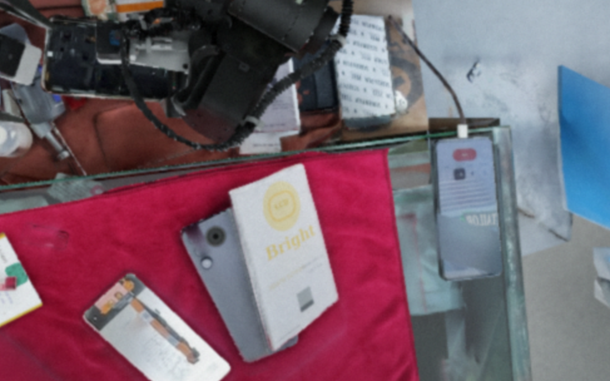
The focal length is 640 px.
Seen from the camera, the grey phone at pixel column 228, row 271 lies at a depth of 731mm.
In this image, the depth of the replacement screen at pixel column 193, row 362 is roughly 734mm.
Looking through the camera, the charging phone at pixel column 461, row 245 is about 790mm away.
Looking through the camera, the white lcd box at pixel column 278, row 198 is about 727mm away.
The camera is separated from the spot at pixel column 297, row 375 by 763mm.
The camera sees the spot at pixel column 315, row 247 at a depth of 741mm.
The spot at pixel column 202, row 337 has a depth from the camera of 738mm.
